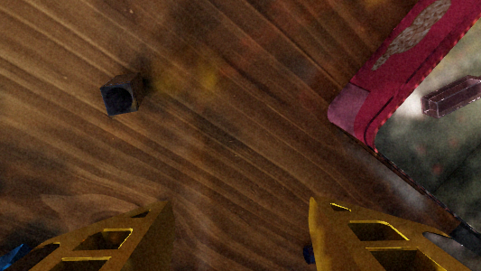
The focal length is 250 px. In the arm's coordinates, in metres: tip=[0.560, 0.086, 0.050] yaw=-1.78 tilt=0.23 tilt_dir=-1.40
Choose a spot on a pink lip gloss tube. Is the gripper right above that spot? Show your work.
Pink lip gloss tube: at (450, 103)
Where the gripper would land: (209, 109)
Error right in the picture ≈ 0.211 m
Error up in the picture ≈ -0.012 m (measured in the arm's xy plane; from this camera angle, the point appears above the landing spot)
Picture right, in the arm's axes = (cos(yaw), sin(yaw)) = (cos(-1.78), sin(-1.78)) = (-0.208, -0.978)
Picture up, in the arm's axes = (-sin(yaw), cos(yaw)) = (0.978, -0.208)
Move = error right × picture right + error up × picture up = 0.211 × (-0.208, -0.978) + (-0.012) × (0.978, -0.208) = (-0.056, -0.204) m
Target = tip + move = (0.560, 0.086) + (-0.056, -0.204) = (0.504, -0.118) m
Distance to move = √((-0.056)² + (-0.204)²) = 0.212 m
Lined up (within 0.02 m)? 0.212 ≥ 0.02, so no
